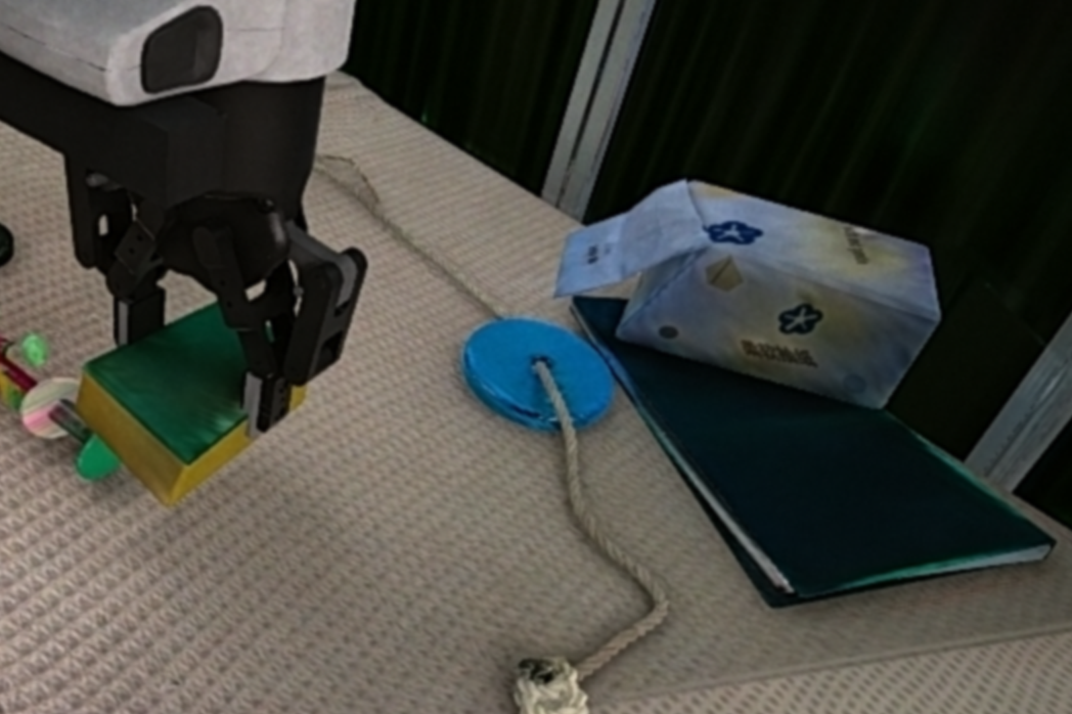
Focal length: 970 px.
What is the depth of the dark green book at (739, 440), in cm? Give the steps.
True size ≈ 30.9 cm
Opposite edges: (569, 310), (923, 580)
Apparent size = sqrt((923 - 569)^2 + (580 - 310)^2) = 445 px
Depth = focal length * true size / apparent size = 970 * 30.9 / 445 = 67.4 cm
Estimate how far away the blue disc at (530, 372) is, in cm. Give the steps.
True size ≈ 10.2 cm
Opposite edges: (463, 350), (610, 399)
Apparent size = sqrt((610 - 463)^2 + (399 - 350)^2) = 155 px
Depth = focal length * true size / apparent size = 970 * 10.2 / 155 = 63.8 cm
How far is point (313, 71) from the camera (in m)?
0.333
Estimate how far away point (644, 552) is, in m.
0.555
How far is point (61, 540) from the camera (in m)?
0.462
